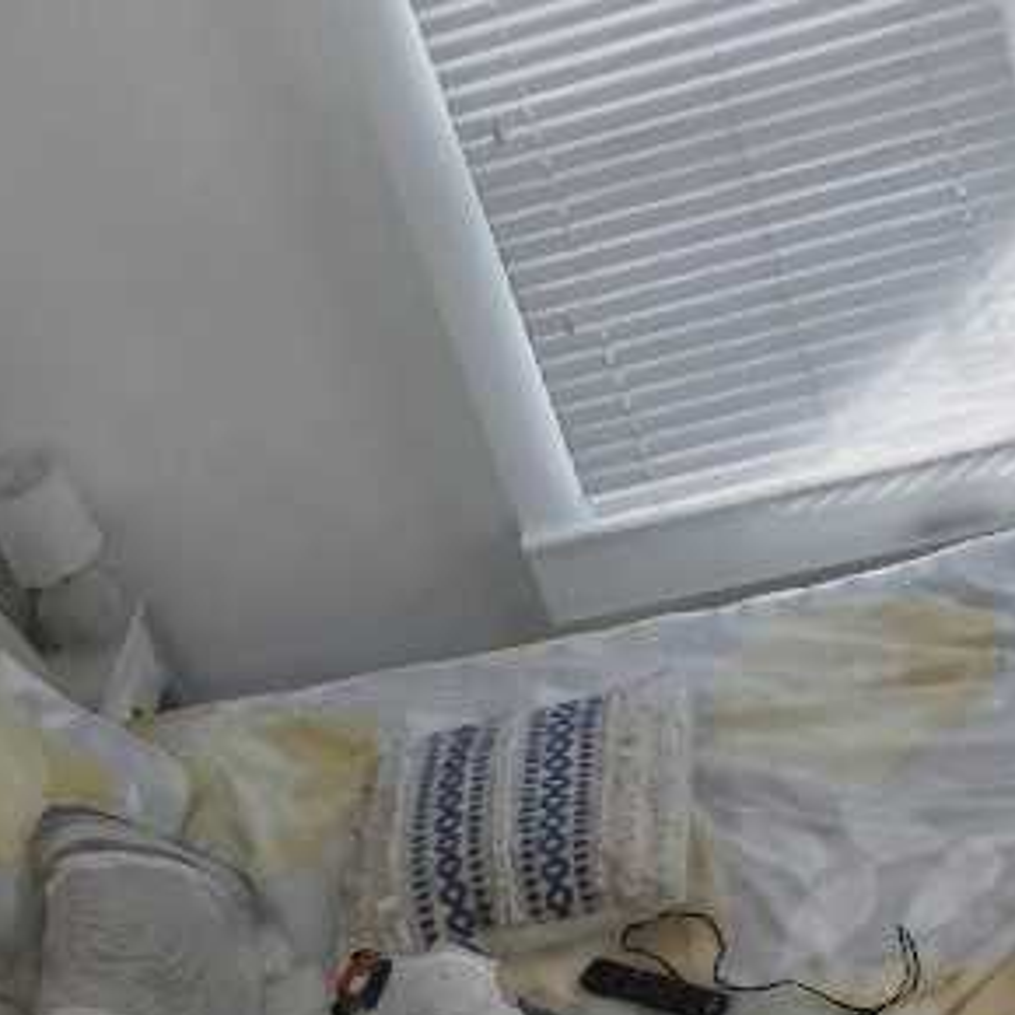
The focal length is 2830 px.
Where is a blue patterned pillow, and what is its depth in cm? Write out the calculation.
Location: (551, 782)
Edges: (346, 873), (689, 793)
Span in pixels = sqrt((689 - 346)^2 + (873 - 793)^2) = 352 px
Actual span: about 47.3 cm
Depth = focal length * actual span / span in pixels = 2830 * 47.3 / 352 = 380.3 cm
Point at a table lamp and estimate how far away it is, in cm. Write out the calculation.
Location: (75, 614)
Edges: (10, 462), (99, 640)
Span in pixels = sqrt((99 - 10)^2 + (640 - 462)^2) = 199 px
Actual span: about 33.3 cm
Depth = focal length * actual span / span in pixels = 2830 * 33.3 / 199 = 473.6 cm
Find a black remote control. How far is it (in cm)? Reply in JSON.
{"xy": [603, 985], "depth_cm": 357.9}
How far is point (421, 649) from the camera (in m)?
4.875
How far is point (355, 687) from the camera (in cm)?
435.0
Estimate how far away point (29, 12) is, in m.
4.311
